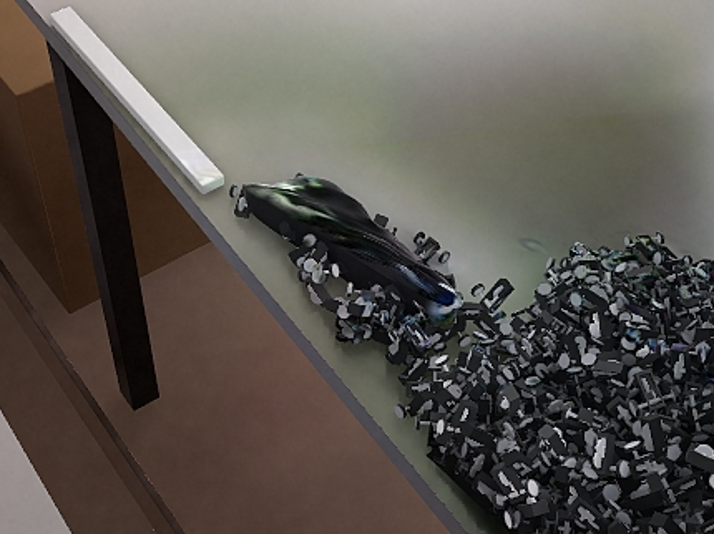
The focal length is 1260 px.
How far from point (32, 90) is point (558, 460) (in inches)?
36.86

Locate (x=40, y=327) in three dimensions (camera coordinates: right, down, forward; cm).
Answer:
(-41.3, 7.9, 165.8)

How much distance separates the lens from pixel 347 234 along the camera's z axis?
2.936 ft

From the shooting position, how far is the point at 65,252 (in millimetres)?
1704

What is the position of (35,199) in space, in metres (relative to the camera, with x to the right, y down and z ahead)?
(-0.415, -0.087, 1.635)

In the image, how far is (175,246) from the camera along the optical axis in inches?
72.51

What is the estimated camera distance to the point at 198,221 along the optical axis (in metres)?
0.980

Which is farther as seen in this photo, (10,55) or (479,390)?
(10,55)

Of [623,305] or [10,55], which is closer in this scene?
[623,305]

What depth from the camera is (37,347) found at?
68.39 inches

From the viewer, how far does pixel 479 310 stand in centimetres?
88.1

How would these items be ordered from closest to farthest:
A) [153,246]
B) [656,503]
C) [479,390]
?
[656,503]
[479,390]
[153,246]

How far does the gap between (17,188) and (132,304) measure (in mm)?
281

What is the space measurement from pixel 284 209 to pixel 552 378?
23.5 cm

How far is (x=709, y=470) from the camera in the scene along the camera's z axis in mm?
703

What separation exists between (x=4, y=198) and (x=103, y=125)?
0.541 metres

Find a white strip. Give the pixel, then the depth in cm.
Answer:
(170, 146), 99.0 cm

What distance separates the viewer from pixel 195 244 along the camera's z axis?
1869mm
